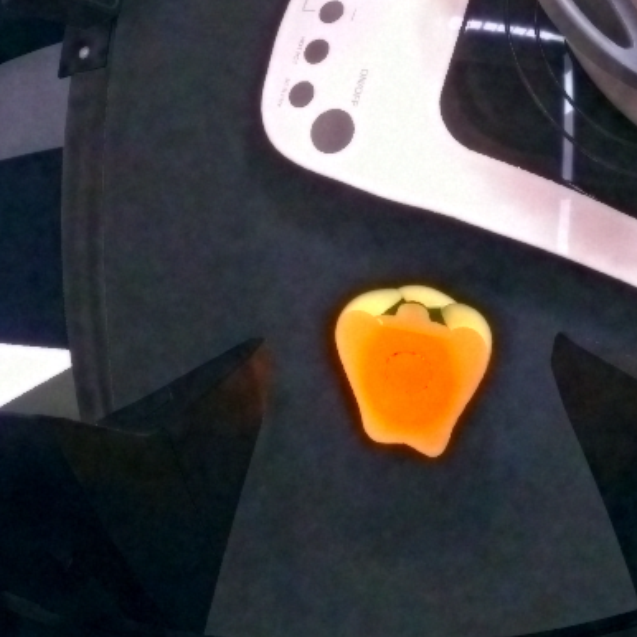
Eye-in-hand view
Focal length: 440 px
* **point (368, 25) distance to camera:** 10.9 centimetres
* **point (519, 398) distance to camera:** 16.0 centimetres
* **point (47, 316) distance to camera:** 32.9 centimetres
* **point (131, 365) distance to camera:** 17.9 centimetres
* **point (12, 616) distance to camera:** 4.1 centimetres
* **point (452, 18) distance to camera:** 10.4 centimetres
